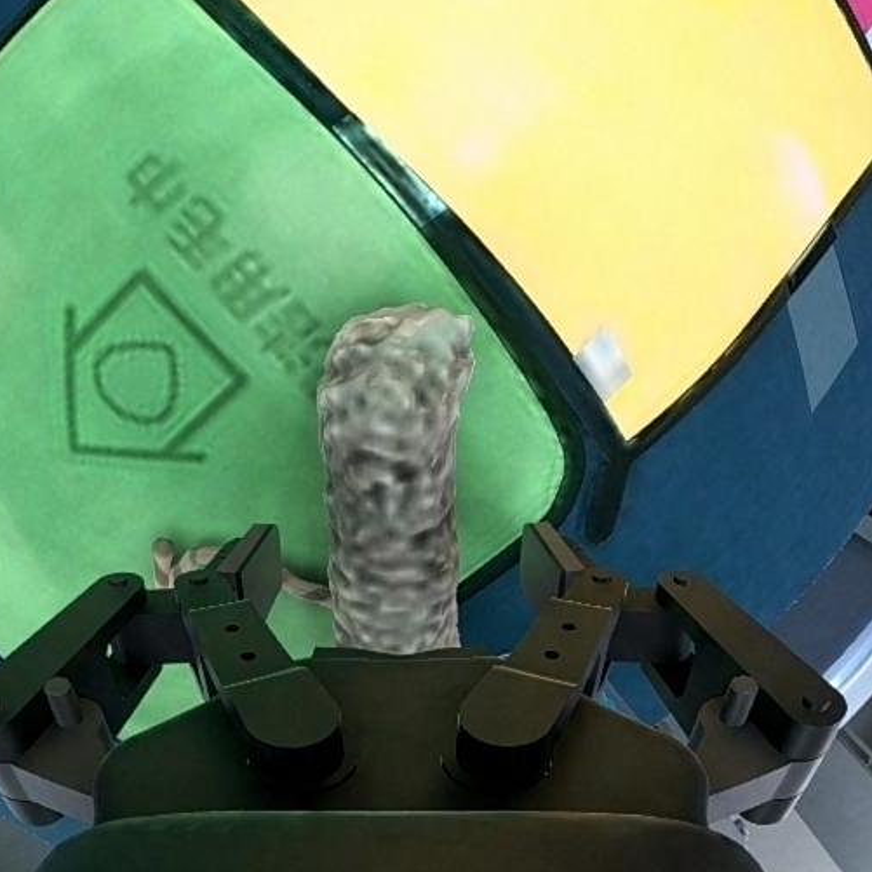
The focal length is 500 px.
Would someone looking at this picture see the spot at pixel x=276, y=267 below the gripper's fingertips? No
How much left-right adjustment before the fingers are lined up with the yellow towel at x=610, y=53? Right 0.077 metres
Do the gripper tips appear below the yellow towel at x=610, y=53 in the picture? Yes
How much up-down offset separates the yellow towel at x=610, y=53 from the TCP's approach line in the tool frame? Up 0.173 metres
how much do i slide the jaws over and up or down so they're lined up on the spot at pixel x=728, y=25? Right 0.143 metres, up 0.207 metres
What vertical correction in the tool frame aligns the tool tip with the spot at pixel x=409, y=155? Up 0.123 metres
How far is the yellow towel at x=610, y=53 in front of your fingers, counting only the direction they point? Approx. 0.012 metres
